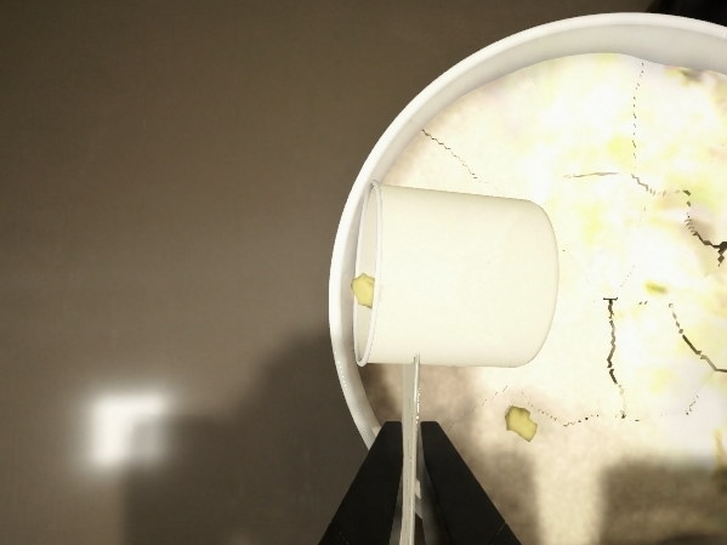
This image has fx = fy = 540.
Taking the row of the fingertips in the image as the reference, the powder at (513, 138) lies above it.
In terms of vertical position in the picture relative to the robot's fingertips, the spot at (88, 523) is further down.
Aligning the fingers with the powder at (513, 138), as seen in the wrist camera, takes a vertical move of 5.2 cm up.
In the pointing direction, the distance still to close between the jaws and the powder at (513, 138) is 7.5 cm.
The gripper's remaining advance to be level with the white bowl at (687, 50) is 8.2 cm.
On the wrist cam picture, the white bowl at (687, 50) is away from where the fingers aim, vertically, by 7.7 cm up.
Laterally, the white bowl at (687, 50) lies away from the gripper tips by 8.5 cm to the right.
